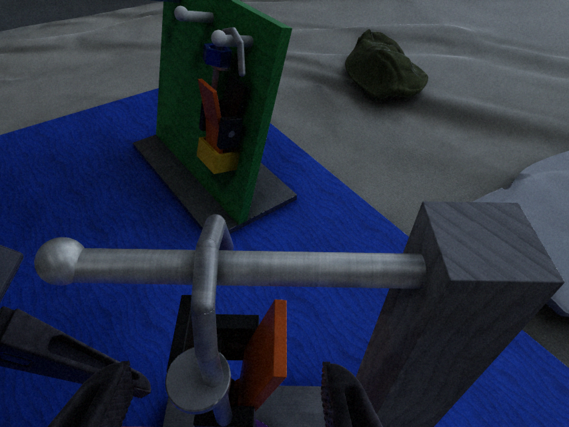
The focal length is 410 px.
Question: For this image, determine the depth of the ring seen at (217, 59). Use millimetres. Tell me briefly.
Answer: Estimated at 311 mm.

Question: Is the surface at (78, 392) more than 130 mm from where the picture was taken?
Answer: no

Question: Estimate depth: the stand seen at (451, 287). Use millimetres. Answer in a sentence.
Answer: It's 80 mm away.

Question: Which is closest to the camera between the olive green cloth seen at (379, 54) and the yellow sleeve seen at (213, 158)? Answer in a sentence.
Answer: It's the yellow sleeve.

